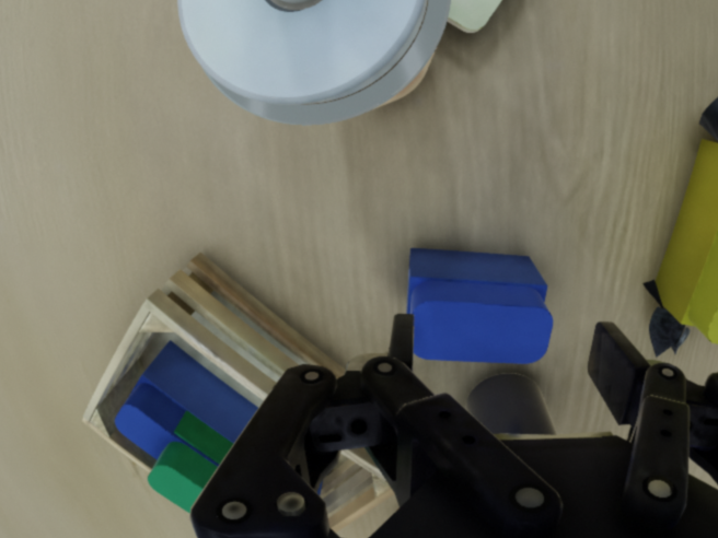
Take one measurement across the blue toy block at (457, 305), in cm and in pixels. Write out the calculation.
Actual span ≈ 5.9 cm
Edge pixels: (407, 303), (549, 311)
Apparent span = √((549 - 407)² + (311 - 303)²) = 142 px
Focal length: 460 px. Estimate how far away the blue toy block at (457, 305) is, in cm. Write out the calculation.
Distance = focal length · actual span / apparent span = 460 · 5.9 / 142 = 19.1 cm
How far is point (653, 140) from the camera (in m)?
0.214
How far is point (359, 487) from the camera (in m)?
0.257
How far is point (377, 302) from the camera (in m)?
0.249
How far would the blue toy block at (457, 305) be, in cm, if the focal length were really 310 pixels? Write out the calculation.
Distance = focal length · actual span / apparent span = 310 · 5.9 / 142 = 12.9 cm
